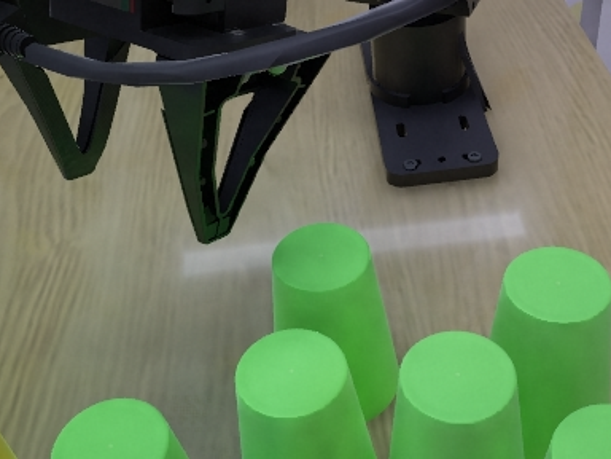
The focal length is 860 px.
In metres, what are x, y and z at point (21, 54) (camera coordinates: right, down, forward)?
(-0.073, -0.045, 0.221)

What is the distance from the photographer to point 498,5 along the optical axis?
67.5 centimetres

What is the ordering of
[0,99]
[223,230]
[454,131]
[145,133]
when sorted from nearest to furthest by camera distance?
[223,230]
[454,131]
[145,133]
[0,99]

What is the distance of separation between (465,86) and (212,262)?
0.689 ft

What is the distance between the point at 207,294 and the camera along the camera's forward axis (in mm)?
478

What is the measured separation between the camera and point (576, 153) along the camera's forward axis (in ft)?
1.74

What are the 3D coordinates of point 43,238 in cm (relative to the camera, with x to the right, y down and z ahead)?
(-16.0, 0.5, 52.8)

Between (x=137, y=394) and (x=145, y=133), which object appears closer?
(x=137, y=394)

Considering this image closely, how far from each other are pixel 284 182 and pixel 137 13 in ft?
0.95

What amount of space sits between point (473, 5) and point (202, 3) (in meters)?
0.31

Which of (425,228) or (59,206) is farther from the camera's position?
(59,206)

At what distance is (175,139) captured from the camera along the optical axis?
28.0 centimetres

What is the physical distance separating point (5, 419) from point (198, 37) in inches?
10.11

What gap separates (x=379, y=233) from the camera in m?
0.50

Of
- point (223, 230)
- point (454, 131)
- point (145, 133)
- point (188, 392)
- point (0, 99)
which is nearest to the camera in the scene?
point (223, 230)

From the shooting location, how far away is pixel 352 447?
33.3 centimetres

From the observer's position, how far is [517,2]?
676 mm

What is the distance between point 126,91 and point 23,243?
0.16m

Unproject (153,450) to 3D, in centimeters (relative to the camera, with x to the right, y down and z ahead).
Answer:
(-5.4, 7.8, 30.5)

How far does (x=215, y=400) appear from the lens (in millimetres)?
423

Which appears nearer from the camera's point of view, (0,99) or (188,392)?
(188,392)

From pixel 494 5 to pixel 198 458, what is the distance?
0.44 meters

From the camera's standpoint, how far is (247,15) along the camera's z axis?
270 millimetres
